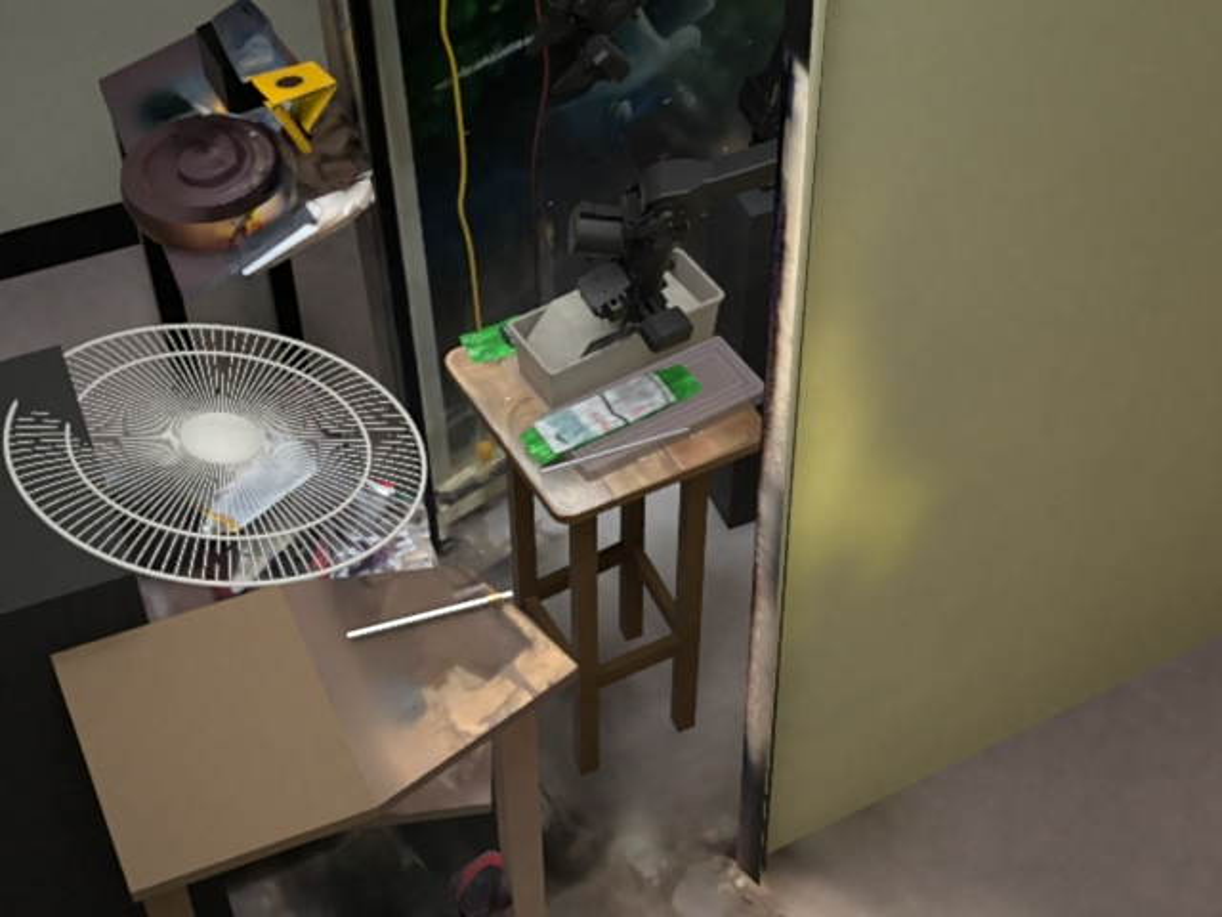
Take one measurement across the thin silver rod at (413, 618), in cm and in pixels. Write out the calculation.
Physical size ~ 18.9 cm
Endpoints: (347, 635), (512, 594)
Apparent size = sqrt((512 - 347)**2 + (635 - 594)**2) = 170 px
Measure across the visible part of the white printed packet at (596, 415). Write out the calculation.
Physical size ~ 18.0 cm
Endpoints: (544, 438), (665, 386)
Apparent size = sqrt((665 - 544)**2 + (438 - 386)**2) = 132 px
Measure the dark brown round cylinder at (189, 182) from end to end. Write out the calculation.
Physical size ~ 22.6 cm
Endpoints: (120, 182), (295, 182)
Apparent size = 295 - 120 = 175 px
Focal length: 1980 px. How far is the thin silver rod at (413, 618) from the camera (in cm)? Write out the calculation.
Distance = focal length * physical size / apparent size = 1980 * 18.9 / 170 = 220.1 cm
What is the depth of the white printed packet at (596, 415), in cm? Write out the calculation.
Distance = focal length * physical size / apparent size = 1980 * 18.0 / 132 = 270.0 cm
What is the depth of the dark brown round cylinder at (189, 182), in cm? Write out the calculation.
Distance = focal length * physical size / apparent size = 1980 * 22.6 / 175 = 255.7 cm
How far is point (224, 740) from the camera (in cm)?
211.3
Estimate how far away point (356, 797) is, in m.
2.066
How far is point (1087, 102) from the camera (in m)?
2.085
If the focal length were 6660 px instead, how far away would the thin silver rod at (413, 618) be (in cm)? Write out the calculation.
Distance = focal length * physical size / apparent size = 6660 * 18.9 / 170 = 740.4 cm
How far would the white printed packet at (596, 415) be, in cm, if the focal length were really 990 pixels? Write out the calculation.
Distance = focal length * physical size / apparent size = 990 * 18.0 / 132 = 135.0 cm
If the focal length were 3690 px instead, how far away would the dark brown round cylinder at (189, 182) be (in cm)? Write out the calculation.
Distance = focal length * physical size / apparent size = 3690 * 22.6 / 175 = 476.5 cm
